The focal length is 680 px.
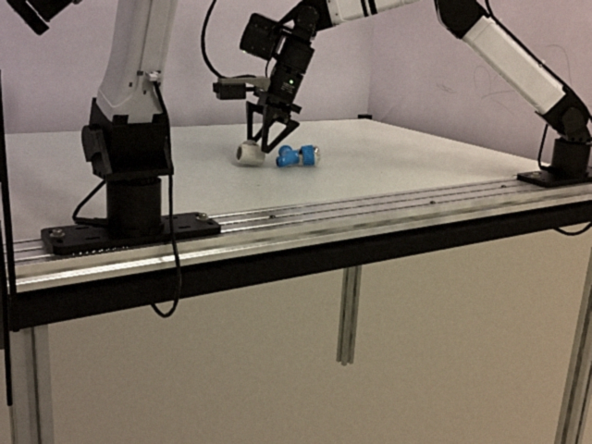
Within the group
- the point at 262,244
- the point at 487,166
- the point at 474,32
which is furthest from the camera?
the point at 487,166

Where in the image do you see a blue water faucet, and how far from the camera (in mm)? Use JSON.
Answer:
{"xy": [283, 160], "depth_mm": 1233}

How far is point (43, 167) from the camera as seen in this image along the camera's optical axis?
1148 millimetres

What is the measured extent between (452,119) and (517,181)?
53.8cm

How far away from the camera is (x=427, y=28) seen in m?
1.722

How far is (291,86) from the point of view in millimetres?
1219

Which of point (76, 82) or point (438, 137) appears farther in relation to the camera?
point (438, 137)

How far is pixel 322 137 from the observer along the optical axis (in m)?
1.587

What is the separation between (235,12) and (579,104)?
0.849m

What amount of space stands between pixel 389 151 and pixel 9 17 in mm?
827

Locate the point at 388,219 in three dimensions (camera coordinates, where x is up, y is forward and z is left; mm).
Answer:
(3, 962, -131)

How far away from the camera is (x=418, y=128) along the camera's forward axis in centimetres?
179.4

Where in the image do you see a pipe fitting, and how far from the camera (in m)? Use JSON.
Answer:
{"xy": [248, 150], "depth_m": 1.227}

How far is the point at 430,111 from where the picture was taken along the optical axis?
175.1 centimetres

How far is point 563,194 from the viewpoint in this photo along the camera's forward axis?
1181 millimetres

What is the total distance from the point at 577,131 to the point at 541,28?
1.291ft

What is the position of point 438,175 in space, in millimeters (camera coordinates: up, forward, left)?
(86, 1263, -264)

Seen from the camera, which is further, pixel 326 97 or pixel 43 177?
pixel 326 97

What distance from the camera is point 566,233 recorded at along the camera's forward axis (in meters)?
1.218
